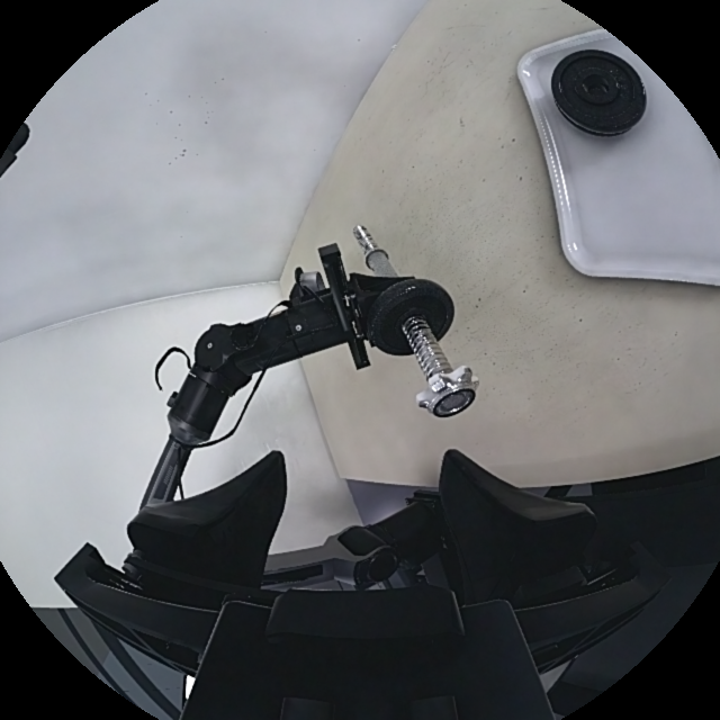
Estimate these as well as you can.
Q: Please compute the straight-line distance between point (429, 273) and the silver dumbbell bar at (437, 358).
A: About 0.195 m
Q: Is point (429, 273) more in the foreground than the silver star nut at (425, 399)?
A: No
Q: Which one is deeper in the image, point (582, 411) or point (460, 466)?
A: Point (582, 411)
Q: is the camera less than 0.59 m away from the black plate at (380, 316)
A: Yes
Q: Depth of the silver dumbbell bar at (437, 358) from the viewer?
A: About 0.232 m
